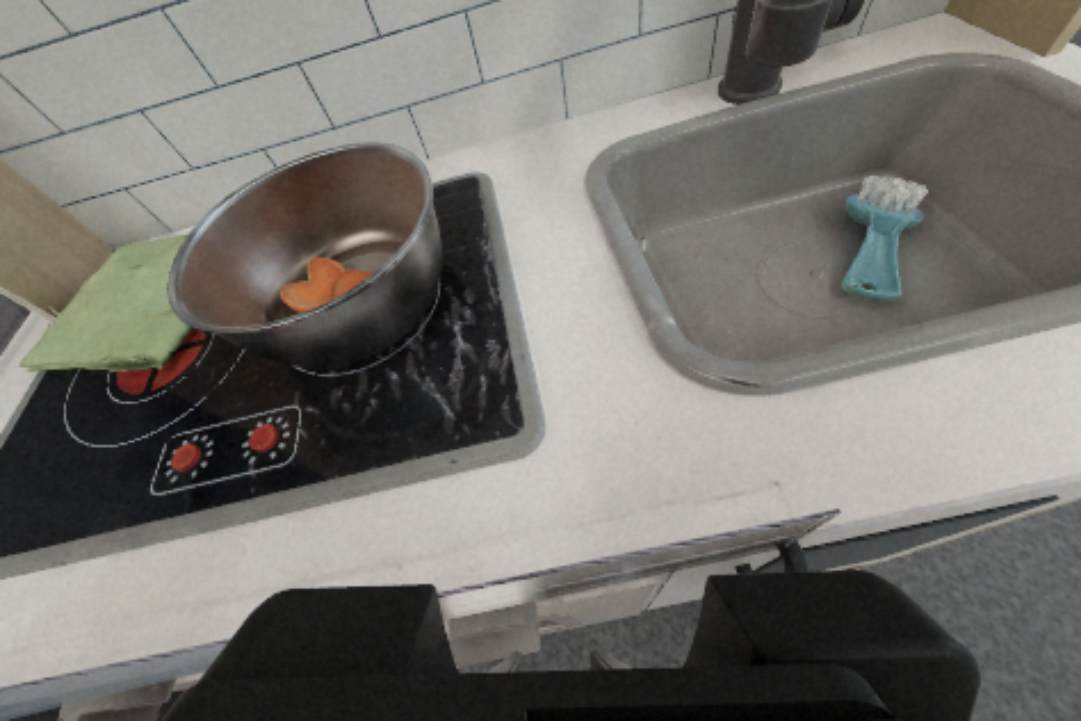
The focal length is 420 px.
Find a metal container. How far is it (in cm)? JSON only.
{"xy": [377, 213], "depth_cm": 24.0}
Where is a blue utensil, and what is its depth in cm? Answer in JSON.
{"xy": [874, 211], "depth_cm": 25.2}
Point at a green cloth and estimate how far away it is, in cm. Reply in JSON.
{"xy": [103, 325], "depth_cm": 24.5}
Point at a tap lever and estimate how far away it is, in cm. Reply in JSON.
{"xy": [856, 3], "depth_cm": 22.7}
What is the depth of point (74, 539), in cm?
17.6
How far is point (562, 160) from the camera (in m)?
0.266
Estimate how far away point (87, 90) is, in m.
0.236
